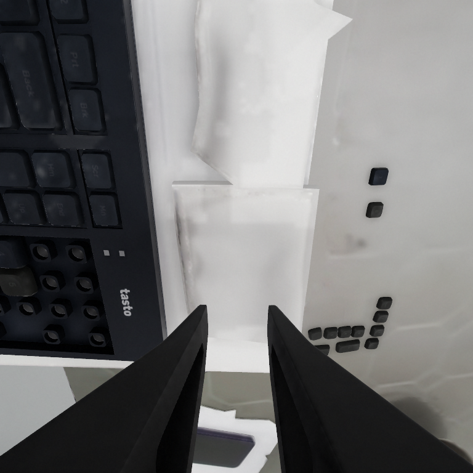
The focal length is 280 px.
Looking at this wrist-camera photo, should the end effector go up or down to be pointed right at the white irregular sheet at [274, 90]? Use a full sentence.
To aim directly at the white irregular sheet at [274, 90], the end effector must shift, in its own camera frame, up.
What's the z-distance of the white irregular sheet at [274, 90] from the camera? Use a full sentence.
From the lens, the white irregular sheet at [274, 90] is about 11.4 cm away.
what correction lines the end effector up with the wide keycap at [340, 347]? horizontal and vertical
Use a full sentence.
The end effector points straight at the wide keycap at [340, 347] after shifting 14.6 cm right and 23.9 cm down.
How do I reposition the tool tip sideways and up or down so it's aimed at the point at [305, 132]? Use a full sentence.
Centering the claw on the point at [305, 132] means moving it 2.9 cm right and 6.7 cm up.
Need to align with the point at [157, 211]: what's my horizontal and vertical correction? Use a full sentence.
The horizontal and vertical correction to target the point at [157, 211] is 4.3 cm left and 2.7 cm up.
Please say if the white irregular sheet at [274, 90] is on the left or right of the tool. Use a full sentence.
To center on the white irregular sheet at [274, 90], the arm must translate right.
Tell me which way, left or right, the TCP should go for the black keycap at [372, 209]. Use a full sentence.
To grasp the black keycap at [372, 209], the jaws have to slide right.
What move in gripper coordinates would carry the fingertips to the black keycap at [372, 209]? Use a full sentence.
The gripper should go 14.8 cm right, 2.8 cm down and 20.8 cm forward.
